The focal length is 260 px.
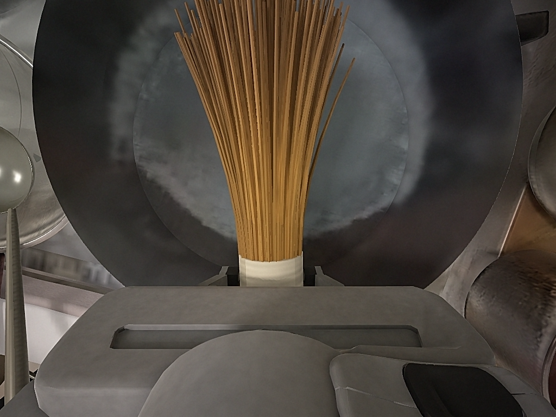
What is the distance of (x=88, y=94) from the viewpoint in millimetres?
272

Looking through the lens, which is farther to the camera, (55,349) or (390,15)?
(390,15)

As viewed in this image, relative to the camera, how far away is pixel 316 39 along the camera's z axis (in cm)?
15.8

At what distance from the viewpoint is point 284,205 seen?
0.181 metres

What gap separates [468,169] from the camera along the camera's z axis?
0.850 ft

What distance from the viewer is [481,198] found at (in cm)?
24.8

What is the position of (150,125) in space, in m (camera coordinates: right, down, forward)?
(-0.146, -0.095, 0.302)

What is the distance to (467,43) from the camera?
0.247m

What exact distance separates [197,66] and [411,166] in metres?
0.243

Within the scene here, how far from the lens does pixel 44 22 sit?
0.235 m

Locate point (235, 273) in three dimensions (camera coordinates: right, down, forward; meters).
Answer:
(-0.032, 0.049, 0.199)

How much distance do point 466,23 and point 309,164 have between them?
0.701 feet

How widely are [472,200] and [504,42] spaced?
0.454ft

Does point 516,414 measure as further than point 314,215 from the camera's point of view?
No

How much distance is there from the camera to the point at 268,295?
0.503 feet

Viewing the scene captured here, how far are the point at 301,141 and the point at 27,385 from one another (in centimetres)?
18.0

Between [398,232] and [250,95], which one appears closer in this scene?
[250,95]
